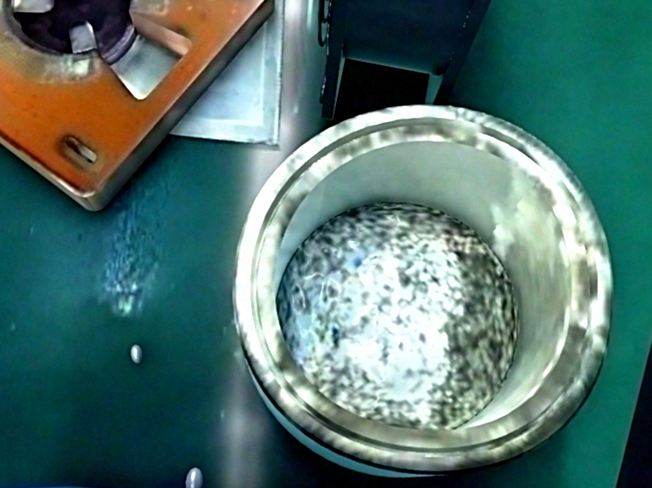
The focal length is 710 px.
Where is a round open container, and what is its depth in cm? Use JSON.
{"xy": [464, 271], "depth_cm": 23.5}
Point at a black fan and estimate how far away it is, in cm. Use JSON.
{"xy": [402, 6], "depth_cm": 18.6}
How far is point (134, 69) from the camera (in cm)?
25.5
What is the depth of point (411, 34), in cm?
19.6
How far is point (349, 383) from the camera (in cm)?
22.6
